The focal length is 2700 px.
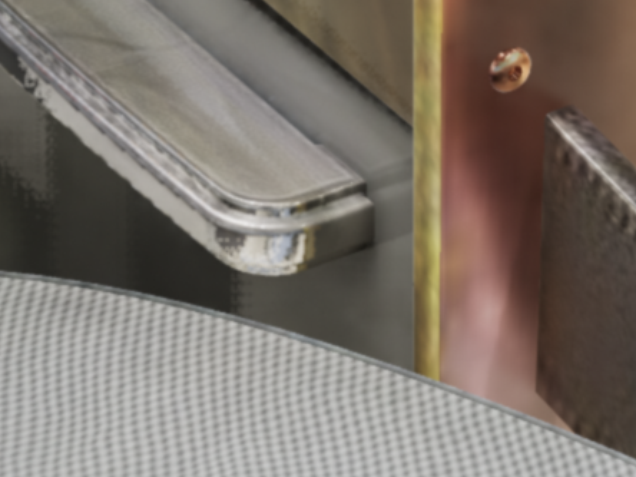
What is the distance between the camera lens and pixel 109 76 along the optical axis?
0.660 m

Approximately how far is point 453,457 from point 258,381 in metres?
0.043

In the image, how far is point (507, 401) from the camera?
23.98 inches

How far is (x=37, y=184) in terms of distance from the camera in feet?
2.639

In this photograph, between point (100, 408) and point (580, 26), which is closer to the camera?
point (100, 408)

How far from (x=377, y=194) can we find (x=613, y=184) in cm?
7.5

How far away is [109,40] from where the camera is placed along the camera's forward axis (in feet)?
2.213

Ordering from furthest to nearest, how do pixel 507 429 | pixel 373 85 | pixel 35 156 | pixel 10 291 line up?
pixel 35 156
pixel 373 85
pixel 10 291
pixel 507 429

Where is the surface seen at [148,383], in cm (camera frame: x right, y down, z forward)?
(-3.2, 2.7, 50.8)

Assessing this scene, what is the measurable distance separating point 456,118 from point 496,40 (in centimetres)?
1.8

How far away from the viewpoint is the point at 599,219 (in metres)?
0.566

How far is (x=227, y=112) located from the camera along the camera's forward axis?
64.5cm

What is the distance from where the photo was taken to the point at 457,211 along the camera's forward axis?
0.573m

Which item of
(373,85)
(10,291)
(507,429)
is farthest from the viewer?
(373,85)

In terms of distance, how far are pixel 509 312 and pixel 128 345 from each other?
110 mm

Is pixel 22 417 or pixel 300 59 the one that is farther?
pixel 300 59

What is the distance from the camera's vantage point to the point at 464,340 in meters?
0.592

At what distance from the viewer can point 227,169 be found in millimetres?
623

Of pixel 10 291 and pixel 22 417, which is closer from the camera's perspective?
pixel 22 417

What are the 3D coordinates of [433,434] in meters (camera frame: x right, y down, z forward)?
(0.021, 0.036, 0.492)

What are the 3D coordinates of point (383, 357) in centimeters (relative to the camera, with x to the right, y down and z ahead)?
(1.5, 2.8, 63.9)

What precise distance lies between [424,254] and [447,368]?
0.028 m
